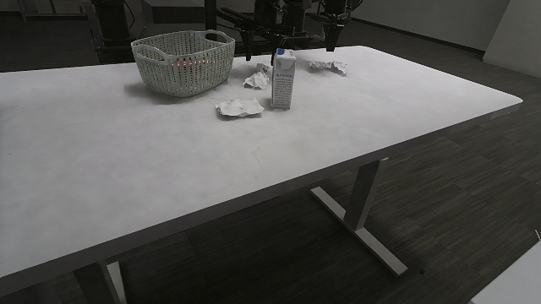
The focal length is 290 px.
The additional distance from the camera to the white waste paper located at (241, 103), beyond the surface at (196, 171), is 17.7 cm.
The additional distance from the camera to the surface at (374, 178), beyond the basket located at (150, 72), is 54.0 cm.
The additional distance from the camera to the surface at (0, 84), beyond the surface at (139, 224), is 27.0 cm.
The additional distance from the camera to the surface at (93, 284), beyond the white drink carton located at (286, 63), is 10.8 cm.
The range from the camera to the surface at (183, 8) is 125.8 cm.
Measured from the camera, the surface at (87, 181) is 36.5 cm away.
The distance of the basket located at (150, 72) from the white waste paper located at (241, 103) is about 19.4 cm.
